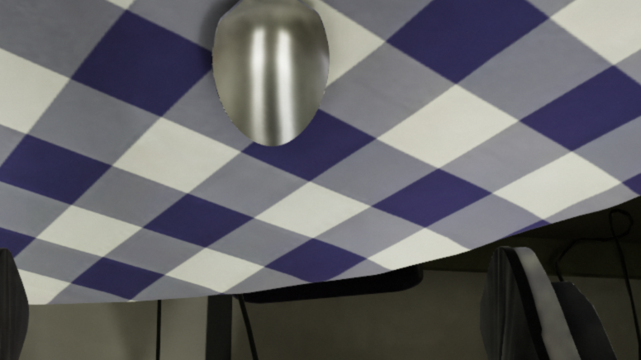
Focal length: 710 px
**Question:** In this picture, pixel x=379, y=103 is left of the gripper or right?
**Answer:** right

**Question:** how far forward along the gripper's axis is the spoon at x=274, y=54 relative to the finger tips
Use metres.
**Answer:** 0.123 m

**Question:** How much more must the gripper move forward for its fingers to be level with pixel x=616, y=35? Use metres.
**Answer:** 0.129 m

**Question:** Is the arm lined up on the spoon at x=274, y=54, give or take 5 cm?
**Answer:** yes

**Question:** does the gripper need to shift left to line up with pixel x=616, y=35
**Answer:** no

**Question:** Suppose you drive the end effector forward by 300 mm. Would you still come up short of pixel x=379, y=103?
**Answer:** no

